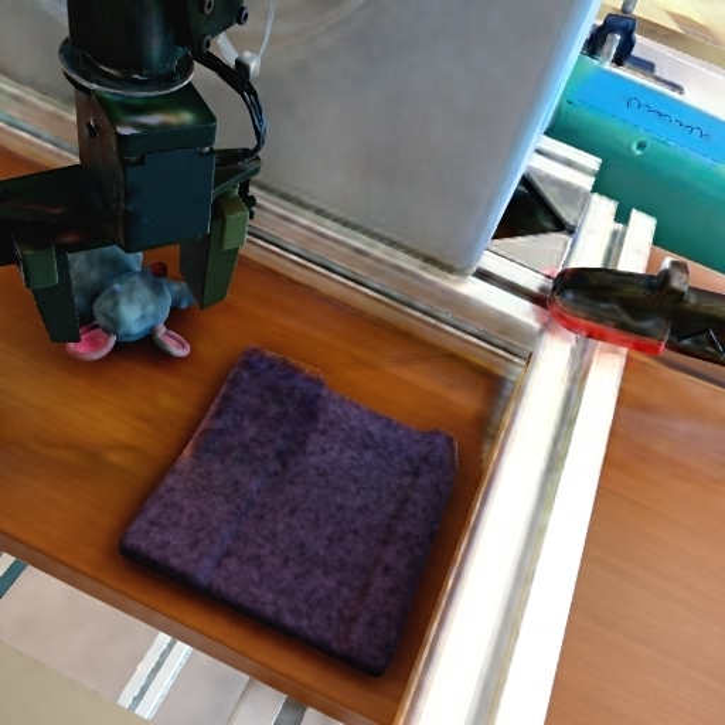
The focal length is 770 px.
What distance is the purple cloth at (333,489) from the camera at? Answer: 30.0 centimeters.
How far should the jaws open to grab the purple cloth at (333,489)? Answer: 10.1 centimeters.
